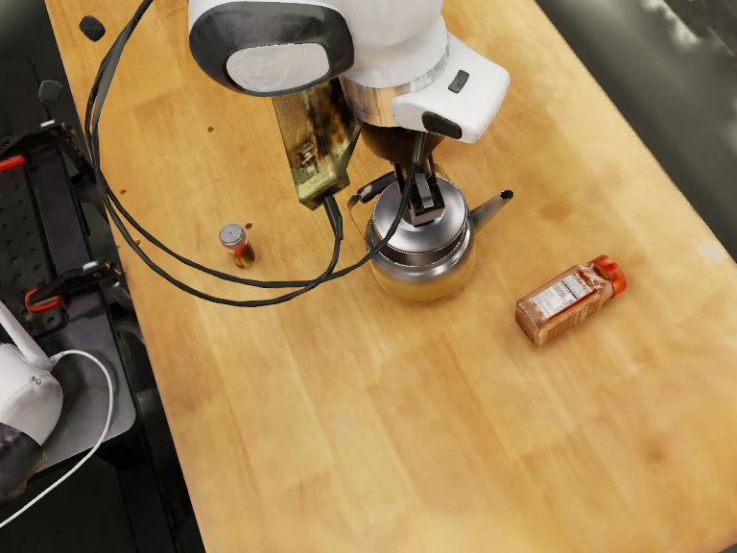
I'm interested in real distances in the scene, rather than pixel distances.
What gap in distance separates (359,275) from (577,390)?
0.260 metres

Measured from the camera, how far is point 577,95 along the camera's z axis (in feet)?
3.149

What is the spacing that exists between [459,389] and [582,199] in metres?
0.257

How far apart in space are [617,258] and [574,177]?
11.2 centimetres

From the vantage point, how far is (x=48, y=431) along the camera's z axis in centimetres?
83.6

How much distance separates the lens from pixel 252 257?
90.6cm

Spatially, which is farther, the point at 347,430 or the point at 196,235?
the point at 196,235

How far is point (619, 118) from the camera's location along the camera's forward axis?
3.068ft

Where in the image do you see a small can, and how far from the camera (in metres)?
(226, 236), 0.870 metres

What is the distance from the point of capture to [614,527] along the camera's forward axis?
2.378 feet

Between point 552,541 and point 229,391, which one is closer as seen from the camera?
point 552,541

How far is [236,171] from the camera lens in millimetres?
983

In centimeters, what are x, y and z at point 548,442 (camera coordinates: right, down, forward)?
(17.0, 15.7, 77.0)

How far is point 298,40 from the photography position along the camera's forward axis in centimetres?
52.8

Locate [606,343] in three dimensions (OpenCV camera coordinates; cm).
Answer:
(23.7, 6.6, 80.8)

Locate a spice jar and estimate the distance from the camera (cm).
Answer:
(571, 286), 79.6 cm

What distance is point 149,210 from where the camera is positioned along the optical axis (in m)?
0.975

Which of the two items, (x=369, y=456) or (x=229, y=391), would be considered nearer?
(x=369, y=456)

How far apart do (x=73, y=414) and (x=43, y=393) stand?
0.208ft
